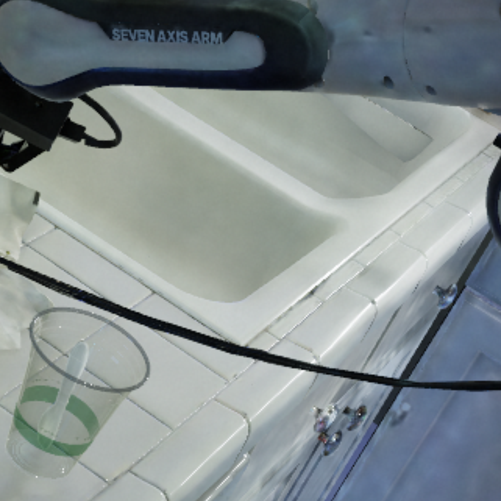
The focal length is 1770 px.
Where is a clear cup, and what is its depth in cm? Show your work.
Pixel: (50, 434)
Edges: (63, 478), (97, 315)
Span in pixels = sqrt((97 - 63)**2 + (478 - 315)**2) = 167 px
Physical span ~ 12.5 cm
Depth = focal length * physical span / span in pixels = 1770 * 12.5 / 167 = 132.5 cm
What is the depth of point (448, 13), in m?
1.064
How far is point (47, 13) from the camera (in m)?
1.200
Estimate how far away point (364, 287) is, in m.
1.763
